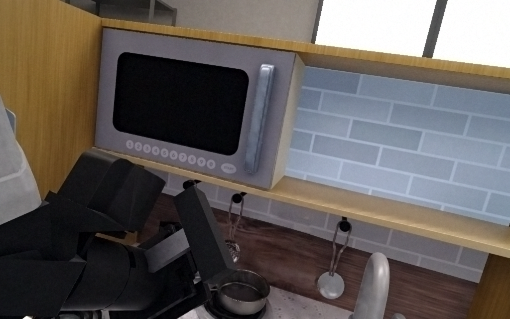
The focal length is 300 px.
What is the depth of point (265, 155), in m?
0.439
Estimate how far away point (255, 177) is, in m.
0.447
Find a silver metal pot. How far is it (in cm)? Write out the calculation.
Pixel: (235, 295)
Edge pixels: (223, 308), (264, 277)
Size in the image = √((264 − 223)² + (308 − 277)²) = 51 px
Real size ≈ 9.6 cm
Distance = focal length × real size / size in the image = 300 × 9.6 / 51 = 56.5 cm
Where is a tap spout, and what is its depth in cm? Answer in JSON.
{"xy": [377, 275], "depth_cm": 37.1}
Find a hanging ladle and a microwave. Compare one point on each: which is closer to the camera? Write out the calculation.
Hanging ladle: pixel (329, 284), depth ≈ 54.9 cm
Microwave: pixel (190, 101), depth ≈ 46.6 cm
Comparison: 46.6 < 54.9
Closer: microwave
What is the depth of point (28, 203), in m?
0.167
